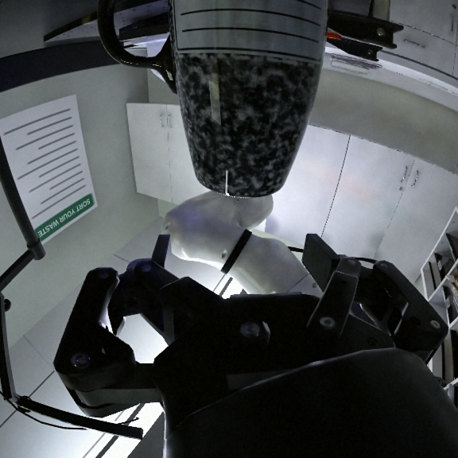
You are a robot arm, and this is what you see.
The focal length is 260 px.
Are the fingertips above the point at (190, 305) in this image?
Yes.
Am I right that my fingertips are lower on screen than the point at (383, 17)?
Yes.
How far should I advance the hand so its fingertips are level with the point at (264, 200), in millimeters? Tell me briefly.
318 mm along the approach axis.
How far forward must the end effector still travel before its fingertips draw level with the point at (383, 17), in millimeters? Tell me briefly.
35 mm from the fingertips.
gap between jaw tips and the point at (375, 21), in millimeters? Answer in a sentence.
I estimate 235 mm.
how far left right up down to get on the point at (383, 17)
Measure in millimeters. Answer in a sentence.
Adjust 141 mm to the right and 197 mm up.
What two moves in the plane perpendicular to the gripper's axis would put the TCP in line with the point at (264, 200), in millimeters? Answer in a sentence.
To center the point at (264, 200) on the tool axis, the gripper moves 112 mm to the right and 66 mm down.
